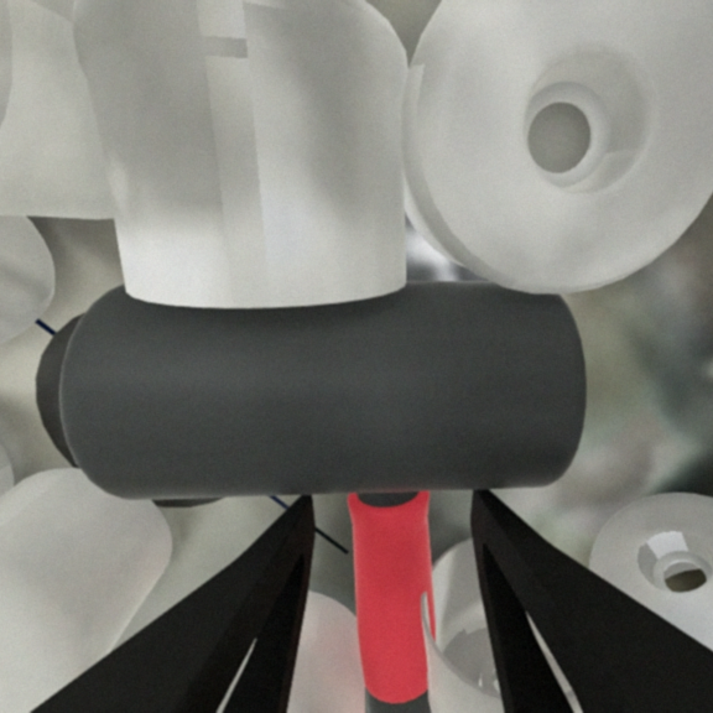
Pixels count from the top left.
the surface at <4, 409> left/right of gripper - left
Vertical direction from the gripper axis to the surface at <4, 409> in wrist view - up
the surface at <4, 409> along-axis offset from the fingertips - 3.1cm
